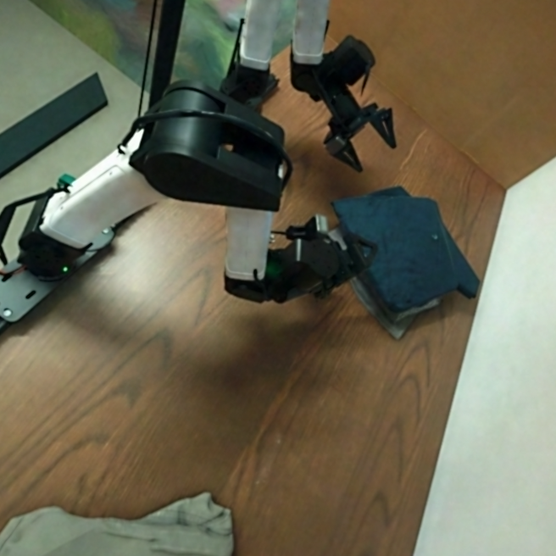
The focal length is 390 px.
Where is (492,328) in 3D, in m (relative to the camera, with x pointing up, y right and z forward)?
(-0.115, 0.492, 0.862)

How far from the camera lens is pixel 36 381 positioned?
55.9cm

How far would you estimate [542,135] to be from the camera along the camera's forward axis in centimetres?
108.8

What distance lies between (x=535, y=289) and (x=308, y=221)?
1.776 ft

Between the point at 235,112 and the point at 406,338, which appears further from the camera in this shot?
the point at 406,338

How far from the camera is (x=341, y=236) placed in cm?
86.0

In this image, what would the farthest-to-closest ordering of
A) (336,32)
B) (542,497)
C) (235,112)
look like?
(336,32), (542,497), (235,112)

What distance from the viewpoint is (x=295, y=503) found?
62.0 cm

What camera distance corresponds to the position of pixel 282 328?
0.74m

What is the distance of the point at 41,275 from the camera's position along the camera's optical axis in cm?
57.7

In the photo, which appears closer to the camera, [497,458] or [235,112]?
[235,112]

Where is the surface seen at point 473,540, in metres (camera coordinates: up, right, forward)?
(-0.405, 0.302, 0.577)

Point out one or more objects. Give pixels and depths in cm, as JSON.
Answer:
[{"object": "dark blue folded clothes", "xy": [413, 225], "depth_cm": 84.0}]

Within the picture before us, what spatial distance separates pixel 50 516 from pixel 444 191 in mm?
1129

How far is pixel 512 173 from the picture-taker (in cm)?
120.4

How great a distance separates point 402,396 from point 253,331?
337 millimetres

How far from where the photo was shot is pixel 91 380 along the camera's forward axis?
58.5 cm

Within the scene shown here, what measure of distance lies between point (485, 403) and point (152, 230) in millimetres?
716
